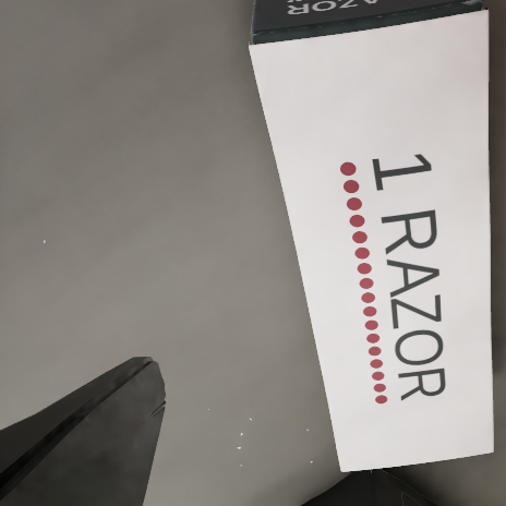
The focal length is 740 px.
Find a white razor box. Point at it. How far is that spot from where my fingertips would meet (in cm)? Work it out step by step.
Where the fingertips would meet: pixel (361, 353), depth ≈ 14.3 cm
White razor box: pixel (384, 133), depth ≈ 19.1 cm
Ahead = object depth - fingertip depth = 19.1 - 14.3 = 4.8 cm
Right of the fingertips ≈ 0.7 cm
Down from the fingertips ≈ -5.0 cm
Total distance = √(ahead² + right² + down²) = √(4.8² + 0.7² + (-5.0)²) = 7.0 cm
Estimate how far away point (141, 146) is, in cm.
22.8
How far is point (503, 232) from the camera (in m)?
0.26
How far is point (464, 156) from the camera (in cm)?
19.6
